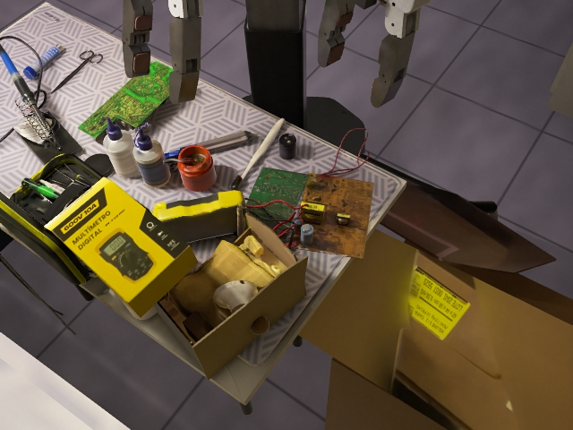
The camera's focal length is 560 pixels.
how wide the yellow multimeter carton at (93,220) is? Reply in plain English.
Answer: The yellow multimeter carton at (93,220): about 0.110 metres.
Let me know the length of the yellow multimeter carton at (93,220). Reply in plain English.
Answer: 0.190 metres, roughly.
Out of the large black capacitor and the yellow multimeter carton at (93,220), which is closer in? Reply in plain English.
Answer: The yellow multimeter carton is nearer the lens.
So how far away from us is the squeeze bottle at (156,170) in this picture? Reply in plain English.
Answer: Around 1.006 metres.
